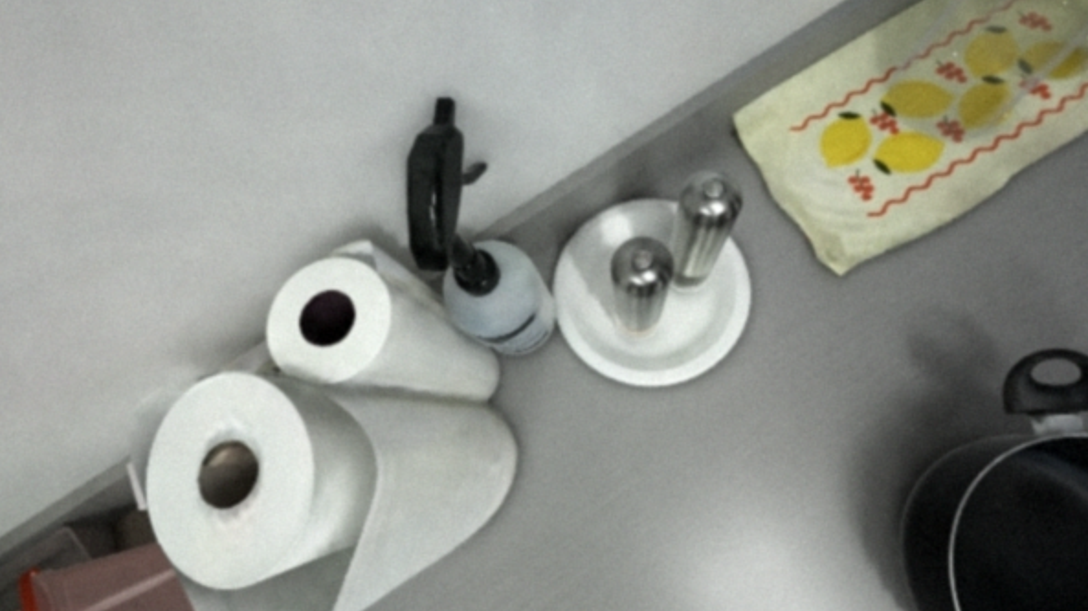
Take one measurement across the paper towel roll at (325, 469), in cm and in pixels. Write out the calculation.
Physical size ≈ 16.8 cm
Edges: (273, 372), (390, 590)
Size in the image = √((390 - 273)² + (590 - 372)²) = 247 px
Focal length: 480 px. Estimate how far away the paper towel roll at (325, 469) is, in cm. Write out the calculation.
Depth = focal length × physical size / size in the image = 480 × 16.8 / 247 = 32.6 cm
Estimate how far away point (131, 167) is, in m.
0.265
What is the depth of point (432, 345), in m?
0.389
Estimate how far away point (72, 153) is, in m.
0.243
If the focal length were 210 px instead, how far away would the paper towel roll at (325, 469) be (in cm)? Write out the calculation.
Depth = focal length × physical size / size in the image = 210 × 16.8 / 247 = 14.3 cm
